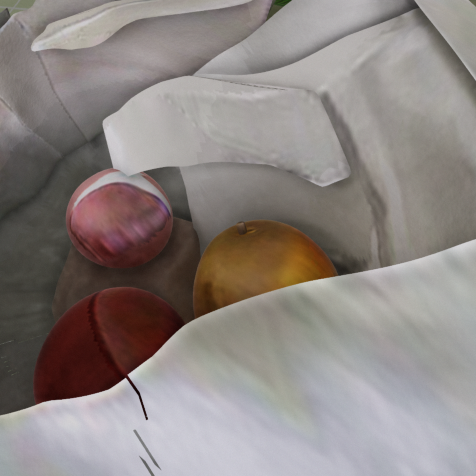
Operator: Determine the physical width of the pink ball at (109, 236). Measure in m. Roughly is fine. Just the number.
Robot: 0.04
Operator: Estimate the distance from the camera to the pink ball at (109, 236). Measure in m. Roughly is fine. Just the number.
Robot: 0.10
